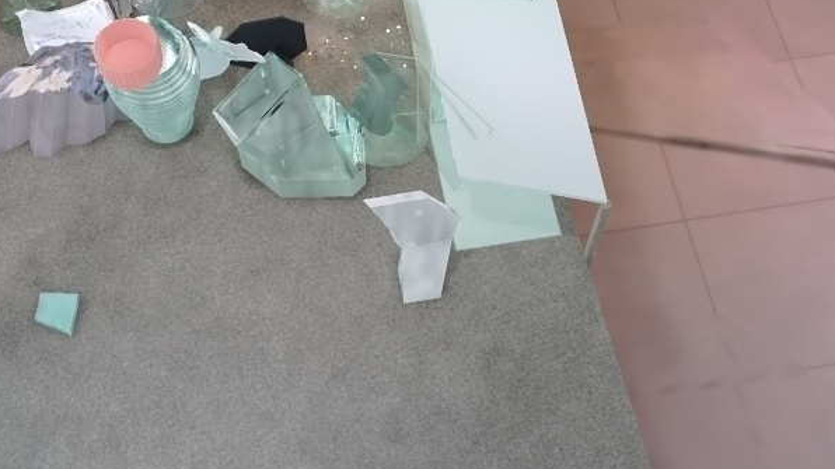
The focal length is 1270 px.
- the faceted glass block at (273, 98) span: 0.9 feet
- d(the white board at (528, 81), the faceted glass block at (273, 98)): 1.4 feet
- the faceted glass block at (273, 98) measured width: 0.6 feet
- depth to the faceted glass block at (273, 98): 6.9 feet
